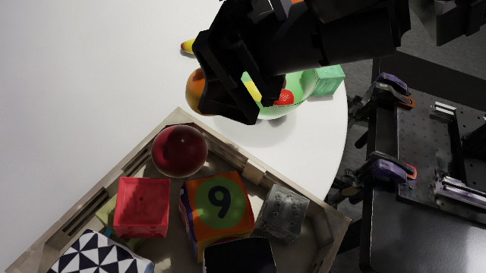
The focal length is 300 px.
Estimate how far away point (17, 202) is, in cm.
39.6
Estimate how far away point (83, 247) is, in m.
0.307
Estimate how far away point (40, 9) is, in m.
0.585
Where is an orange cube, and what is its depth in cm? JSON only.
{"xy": [207, 216], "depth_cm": 34.4}
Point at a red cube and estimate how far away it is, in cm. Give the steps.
Position in the image: (134, 212)
Edges: (115, 207), (168, 209)
Size in the image = √((168 − 115)² + (209 − 207)²) = 53 px
Physical size ≈ 5.3 cm
Distance = focal length × physical size ÷ size in the image = 300 × 5.3 ÷ 53 = 30.0 cm
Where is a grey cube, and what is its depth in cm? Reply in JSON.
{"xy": [283, 216], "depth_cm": 38.9}
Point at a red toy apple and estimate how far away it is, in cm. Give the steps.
Position in the image: (168, 158)
Edges: (151, 151), (207, 151)
Size in the image = 207 − 151 = 56 px
Physical size ≈ 7.7 cm
Distance = focal length × physical size ÷ size in the image = 300 × 7.7 ÷ 56 = 41.2 cm
